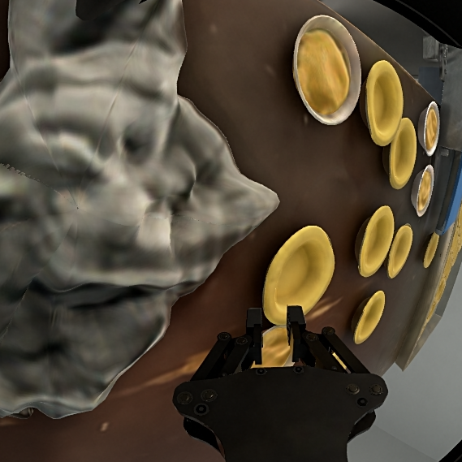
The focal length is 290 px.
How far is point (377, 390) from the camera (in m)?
0.102
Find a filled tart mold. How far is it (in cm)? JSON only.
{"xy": [427, 134], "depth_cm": 32.3}
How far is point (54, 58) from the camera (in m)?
0.065
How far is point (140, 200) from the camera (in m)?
0.089
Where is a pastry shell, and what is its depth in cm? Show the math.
Position in the image: (310, 247)
Opposite edges: (265, 316), (328, 237)
Apparent size = √((328 − 265)² + (316 − 237)²) = 101 px
Actual size ≈ 7.3 cm
Distance from the camera = focal length × actual size / apparent size = 290 × 7.3 / 101 = 21.0 cm
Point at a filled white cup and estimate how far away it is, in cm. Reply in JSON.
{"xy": [333, 89], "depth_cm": 17.7}
